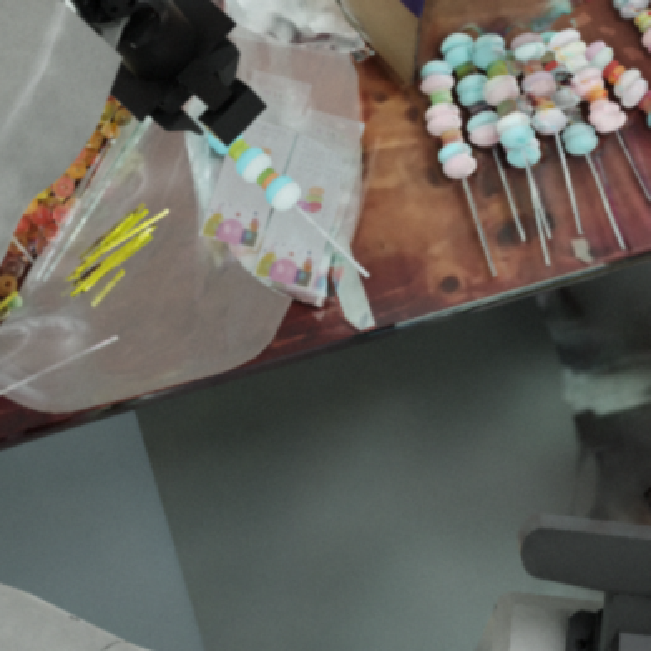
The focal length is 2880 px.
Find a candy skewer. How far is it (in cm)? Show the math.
Pixel: (484, 58)
Edges: (483, 36), (551, 238)
Size in pixels = sqrt((551 - 483)^2 + (238 - 36)^2) = 213 px
Real size: about 17.9 cm
Distance = focal length * real size / size in pixels = 2880 * 17.9 / 213 = 242.0 cm
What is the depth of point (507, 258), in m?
2.31
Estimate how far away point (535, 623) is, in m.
1.75
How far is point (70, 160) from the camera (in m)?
2.05
